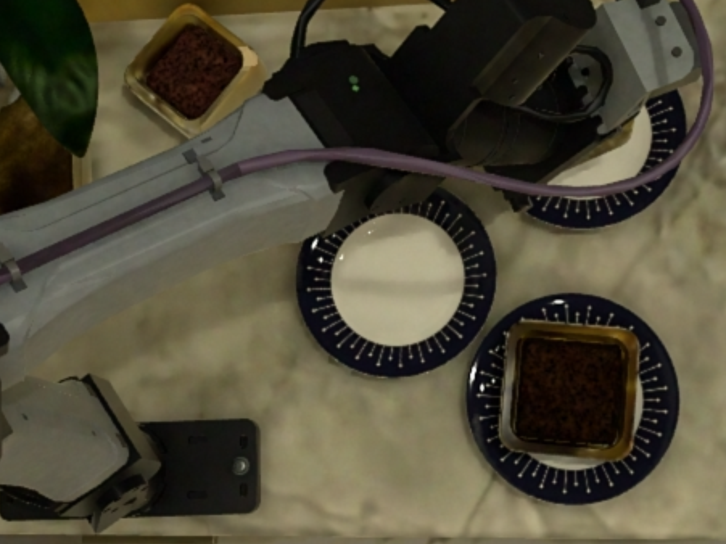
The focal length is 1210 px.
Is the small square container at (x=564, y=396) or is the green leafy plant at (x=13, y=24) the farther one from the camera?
Looking at the small square container at (x=564, y=396) and the green leafy plant at (x=13, y=24), the one further back is the small square container.
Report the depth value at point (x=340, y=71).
Point (x=340, y=71) is at a depth of 23.0 in.
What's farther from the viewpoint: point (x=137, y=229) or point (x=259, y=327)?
Between point (x=137, y=229) and point (x=259, y=327), the greater distance from the camera belongs to point (x=259, y=327).
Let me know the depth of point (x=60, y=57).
From where the picture was taken, point (x=60, y=57) is about 21.9 in away.
